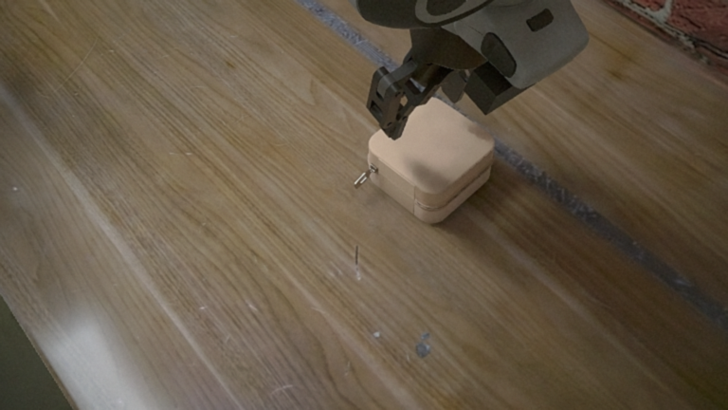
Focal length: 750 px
Looking at this photo, what's the depth of the pink jewelry box near [445, 144], in cm? -> 72.7 cm
Distance of pixel [717, 139] from the lens, in cm? -> 78.9 cm
Less than 100 cm between the lens and pixel [129, 267]? (yes/no) -> Yes
What's the depth of pixel [415, 361] in this frame, in cm? -> 65.4 cm
Camera distance of pixel [707, 351], in cm? -> 65.1 cm
pixel [387, 0] vs pixel [259, 142], which is further away -> Pixel [259, 142]
